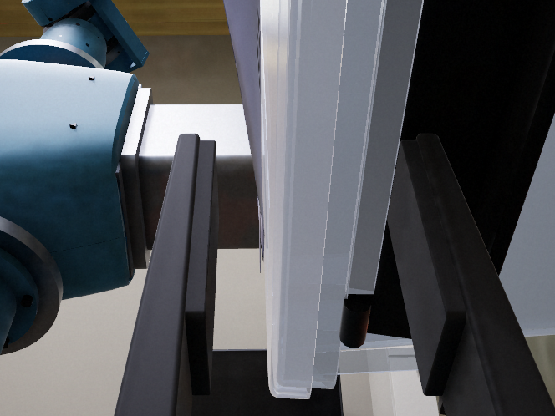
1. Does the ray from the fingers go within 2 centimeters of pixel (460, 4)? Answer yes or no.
no
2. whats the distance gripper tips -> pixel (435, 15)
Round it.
4 centimeters
